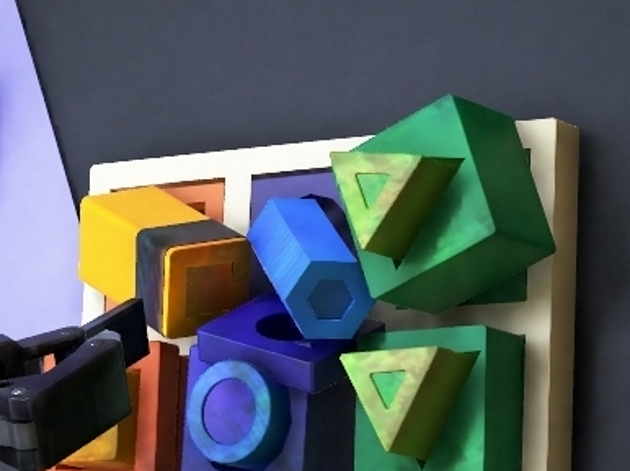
(1) Check which of the surface at x=8, y=126 and the yellow-green triangular peg near x=372, y=196 is farther from the camera.
1: the yellow-green triangular peg near x=372, y=196 2: the surface at x=8, y=126
Solution: 2
(2) Check whether the distance from the camera to the blue round peg near x=235, y=398 exceeds 7 ft.
1: Yes 2: No
Solution: 2
(3) From where this photo was taken, how far away is the surface at x=426, y=339 (feet)? A rough figure will do.
Solution: 4 ft
(4) What's the distance from my viewpoint to the surface at x=7, y=302 (feet)? A rough figure will do.
Solution: 5 ft
(5) Check whether the distance from the camera to the surface at x=624, y=458 is below 2 ft.
1: No 2: Yes
Solution: 1
(6) Depth to the surface at x=490, y=33, please.
1: 7 ft 2: 4 ft
Solution: 2
(7) Less than 8 ft from the camera: is that where the surface at x=64, y=305 is?
1: Yes 2: No
Solution: 1
